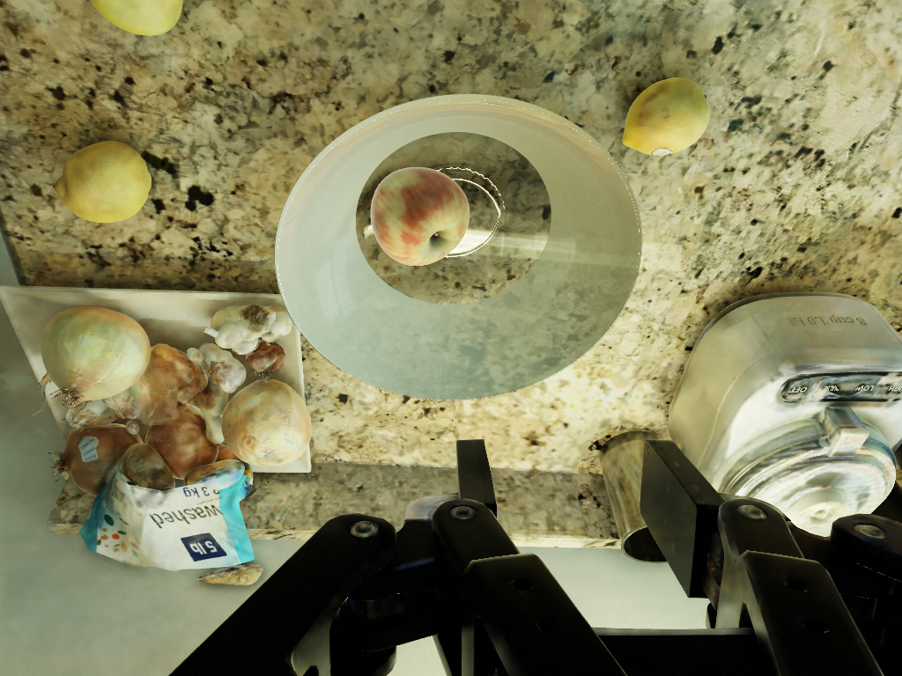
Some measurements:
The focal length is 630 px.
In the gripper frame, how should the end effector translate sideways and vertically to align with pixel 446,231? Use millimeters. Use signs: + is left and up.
+31, +41
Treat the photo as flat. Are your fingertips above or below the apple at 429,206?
Below
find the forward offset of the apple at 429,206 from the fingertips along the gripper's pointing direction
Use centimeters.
35.5
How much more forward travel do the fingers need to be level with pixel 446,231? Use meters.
0.377
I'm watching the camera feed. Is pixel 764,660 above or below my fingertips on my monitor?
Below
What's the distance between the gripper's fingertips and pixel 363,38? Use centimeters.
42.9
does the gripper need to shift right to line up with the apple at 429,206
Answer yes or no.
No
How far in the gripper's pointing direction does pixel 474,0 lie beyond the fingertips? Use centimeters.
36.6
